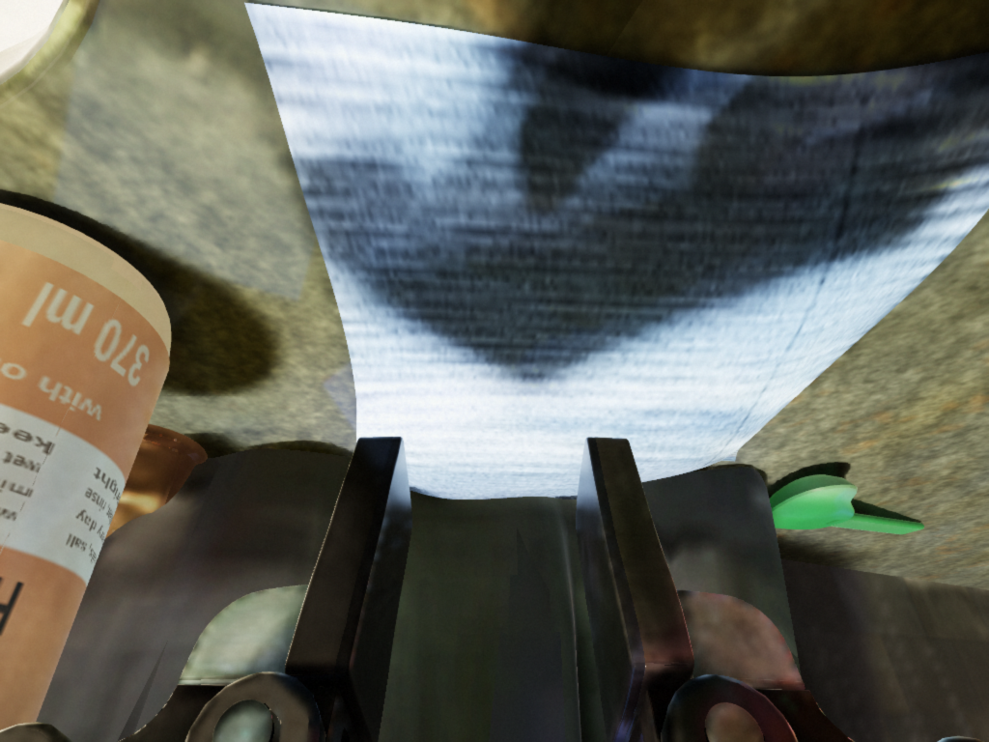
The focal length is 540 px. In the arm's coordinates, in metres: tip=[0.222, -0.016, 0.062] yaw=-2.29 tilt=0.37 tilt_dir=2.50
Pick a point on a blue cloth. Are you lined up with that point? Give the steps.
Blue cloth: at (473, 229)
Going straight down, the gripper lands at: (484, 230)
Error right in the picture ~ -0.003 m
Error up in the picture ~ 0.000 m
Picture right, in the arm's axes = (cos(yaw), sin(yaw)) = (cos(-2.29), sin(-2.29)) = (-0.659, -0.752)
Picture up, in the arm's axes = (-sin(yaw), cos(yaw)) = (0.752, -0.659)
Move = error right * picture right + error up * picture up = -0.003 * (-0.659, -0.752) + 0.000 * (0.752, -0.659) = (0.002, 0.002) m
Goal = tip + move = (0.222, -0.016) + (0.002, 0.002) = (0.224, -0.014) m
Distance to move = sqrt(0.002**2 + 0.002**2) = 0.003 m
Lined up (within 0.02 m)? 0.003 < 0.02, so yes
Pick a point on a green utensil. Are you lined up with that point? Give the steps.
Green utensil: at (821, 495)
Going straight down, the gripper lands at: (484, 230)
Error right in the picture ~ 0.160 m
Error up in the picture ~ -0.163 m
Picture right, in the arm's axes = (cos(yaw), sin(yaw)) = (cos(-2.29), sin(-2.29)) = (-0.659, -0.752)
Picture up, in the arm's axes = (-sin(yaw), cos(yaw)) = (0.752, -0.659)
Move = error right * picture right + error up * picture up = 0.160 * (-0.659, -0.752) + (-0.163) * (0.752, -0.659) = (-0.228, -0.013) m
Goal = tip + move = (0.222, -0.016) + (-0.228, -0.013) = (-0.006, -0.029) m
Distance to move = sqrt((-0.228)**2 + (-0.013)**2) = 0.228 m
Lined up (within 0.02 m)? 0.228 >= 0.02, so no
